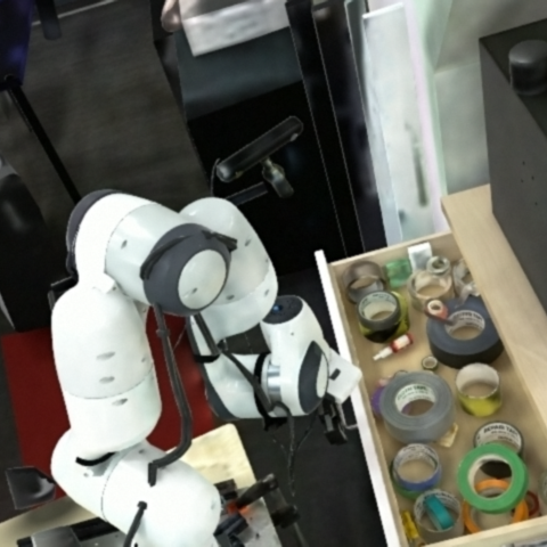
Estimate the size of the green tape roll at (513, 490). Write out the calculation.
Physical span ≈ 11.9 cm
Edge pixels: (467, 453), (518, 504)
Span in the image = √((518 - 467)² + (504 - 453)²) = 72 px
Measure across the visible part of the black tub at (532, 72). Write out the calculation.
Physical span ≈ 8.4 cm
Edge pixels: (531, 40), (531, 95)
Span in the image = 95 - 40 = 55 px
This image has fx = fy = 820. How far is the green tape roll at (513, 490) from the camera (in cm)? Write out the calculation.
Distance = focal length × physical span / span in the image = 820 × 11.9 / 72 = 135.5 cm
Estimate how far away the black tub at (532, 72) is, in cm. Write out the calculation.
Distance = focal length × physical span / span in the image = 820 × 8.4 / 55 = 125.2 cm
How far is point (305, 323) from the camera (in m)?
1.239
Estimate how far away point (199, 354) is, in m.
1.165
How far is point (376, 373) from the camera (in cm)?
169.6
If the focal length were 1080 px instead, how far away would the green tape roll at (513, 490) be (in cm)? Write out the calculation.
Distance = focal length × physical span / span in the image = 1080 × 11.9 / 72 = 178.5 cm
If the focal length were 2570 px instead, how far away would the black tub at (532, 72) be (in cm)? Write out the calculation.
Distance = focal length × physical span / span in the image = 2570 × 8.4 / 55 = 392.5 cm
